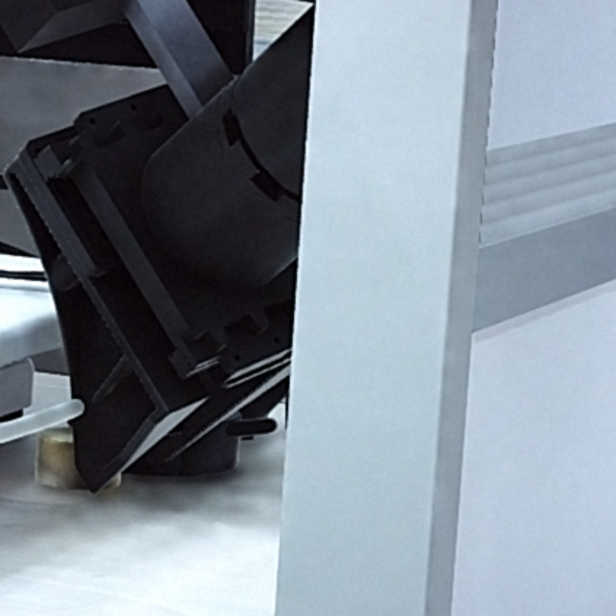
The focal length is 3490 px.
Verify: point 111,360 has smaller depth from the camera than point 524,222. no
What's the depth to point 271,303 (cm)? 114.8
Estimate the camera's range to point 91,207. Measure in cm. 113.5
Camera-to-point 533,72 range (cm)? 81.6
Please estimate how far point 524,222 lies from point 271,303. Measure in cm. 37.7
